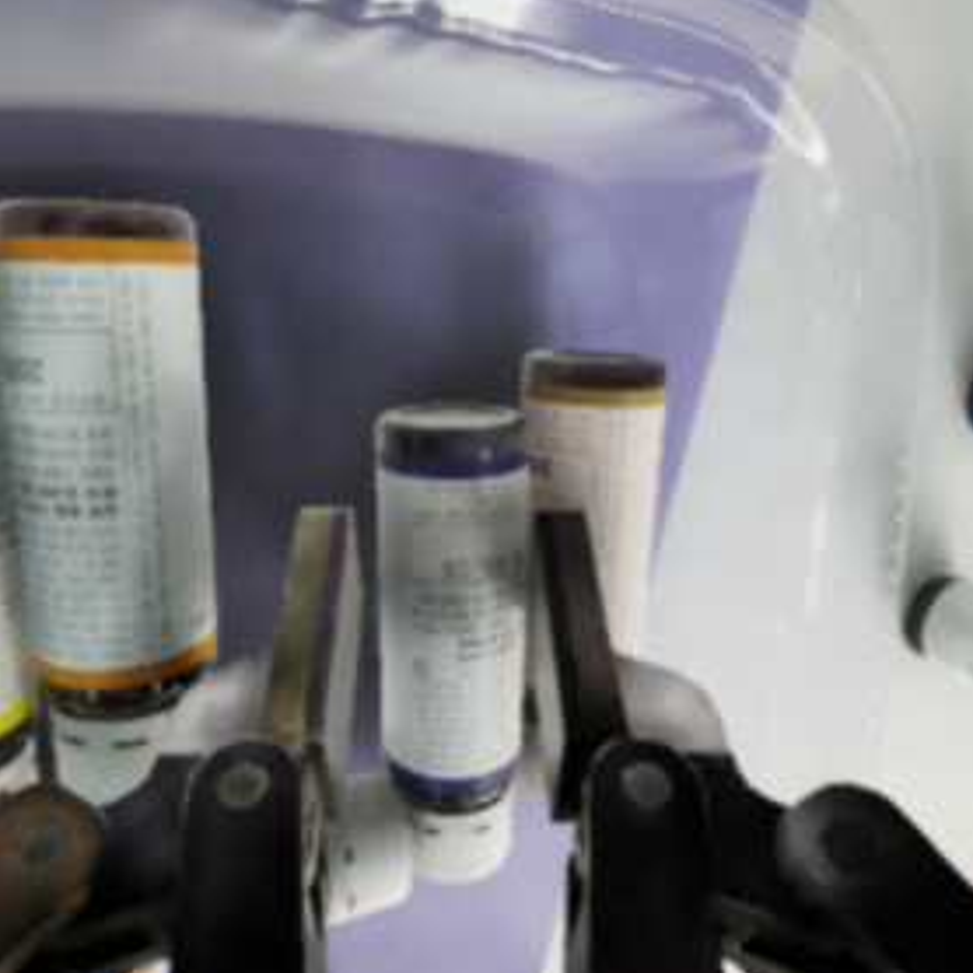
I'd like to know the width of the white bottle at [442, 663]. Give it in millimetres.

22 millimeters.

What's the physical length of the white bottle at [442, 663] in millimetres?

64 millimeters.

